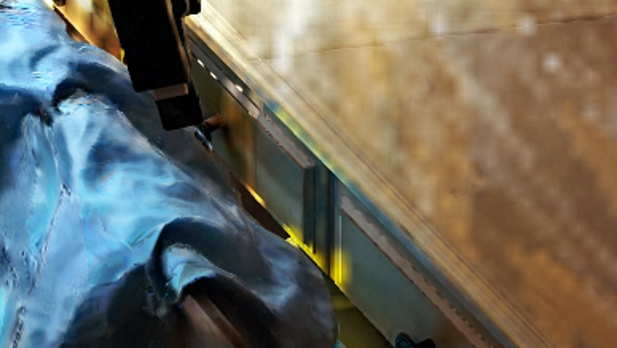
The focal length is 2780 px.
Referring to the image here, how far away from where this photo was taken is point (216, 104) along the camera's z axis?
6.581ft

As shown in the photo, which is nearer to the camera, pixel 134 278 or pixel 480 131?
pixel 134 278

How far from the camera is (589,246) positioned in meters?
1.78

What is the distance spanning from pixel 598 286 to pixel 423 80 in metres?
0.23

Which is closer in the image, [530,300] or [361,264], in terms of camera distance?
[530,300]

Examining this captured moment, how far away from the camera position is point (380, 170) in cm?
183.9

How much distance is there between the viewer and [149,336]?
1762mm

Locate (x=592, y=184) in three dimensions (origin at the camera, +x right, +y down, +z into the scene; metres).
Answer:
(0.186, 0.007, 1.828)

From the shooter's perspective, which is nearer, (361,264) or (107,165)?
(107,165)

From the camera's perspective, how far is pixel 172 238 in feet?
5.65

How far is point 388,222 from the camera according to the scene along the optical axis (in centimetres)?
182.1

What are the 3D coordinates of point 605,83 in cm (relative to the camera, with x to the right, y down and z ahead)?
(20.3, -6.2, 190.3)

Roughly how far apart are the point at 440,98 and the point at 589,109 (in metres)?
0.10

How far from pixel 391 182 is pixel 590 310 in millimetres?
170

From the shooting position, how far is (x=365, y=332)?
6.822 ft

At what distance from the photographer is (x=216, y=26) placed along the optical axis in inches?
76.80

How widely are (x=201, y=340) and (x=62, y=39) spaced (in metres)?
0.24

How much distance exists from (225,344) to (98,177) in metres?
0.14

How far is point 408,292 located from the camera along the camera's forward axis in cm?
184.6

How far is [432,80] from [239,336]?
0.988 feet

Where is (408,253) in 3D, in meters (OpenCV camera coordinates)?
(0.066, 0.052, 1.838)
